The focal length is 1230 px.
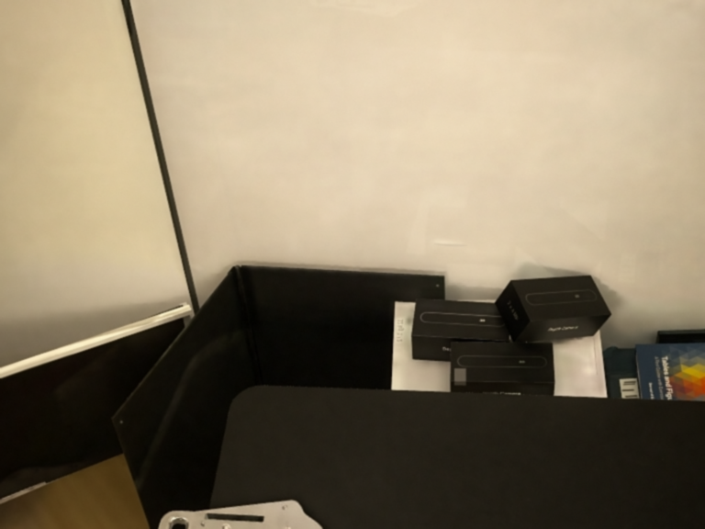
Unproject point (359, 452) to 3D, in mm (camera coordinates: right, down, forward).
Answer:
(12, 323, 2106)

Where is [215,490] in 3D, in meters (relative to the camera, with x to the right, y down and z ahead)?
(-0.232, 0.382, 2.071)

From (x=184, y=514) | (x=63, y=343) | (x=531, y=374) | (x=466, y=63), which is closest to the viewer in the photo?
(x=184, y=514)

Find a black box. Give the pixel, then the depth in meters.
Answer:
[553,316], 2.401 meters

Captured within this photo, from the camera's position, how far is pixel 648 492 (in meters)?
2.013

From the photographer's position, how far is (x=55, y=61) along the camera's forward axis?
2.315 meters

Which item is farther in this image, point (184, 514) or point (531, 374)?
point (531, 374)

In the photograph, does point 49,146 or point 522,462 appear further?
point 49,146

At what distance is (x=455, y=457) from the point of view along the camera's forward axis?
2.085m

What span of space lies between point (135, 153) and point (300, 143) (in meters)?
0.345

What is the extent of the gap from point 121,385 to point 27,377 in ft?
0.813

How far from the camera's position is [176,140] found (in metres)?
2.418

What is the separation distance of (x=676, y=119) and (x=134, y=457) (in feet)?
4.074

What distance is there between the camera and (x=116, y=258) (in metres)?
2.695

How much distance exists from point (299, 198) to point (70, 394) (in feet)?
2.407

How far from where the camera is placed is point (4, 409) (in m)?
2.696

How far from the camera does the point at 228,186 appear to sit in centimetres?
248.9

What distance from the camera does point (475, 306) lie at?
249.3 centimetres
